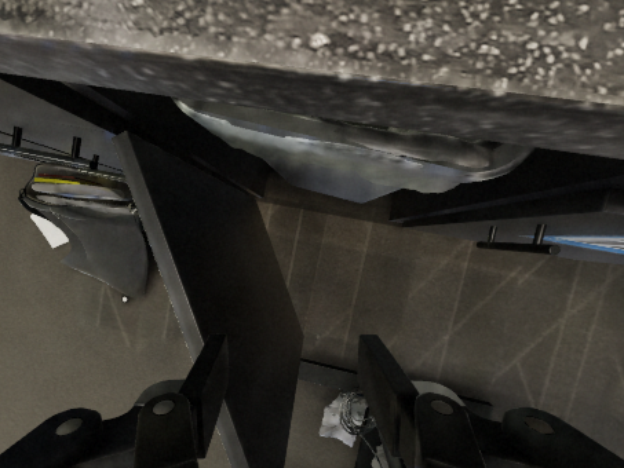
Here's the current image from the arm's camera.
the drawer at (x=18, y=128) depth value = 34.5 centimetres.
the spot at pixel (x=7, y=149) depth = 34.0 centimetres.
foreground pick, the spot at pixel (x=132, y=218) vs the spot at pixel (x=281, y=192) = The spot at pixel (x=132, y=218).
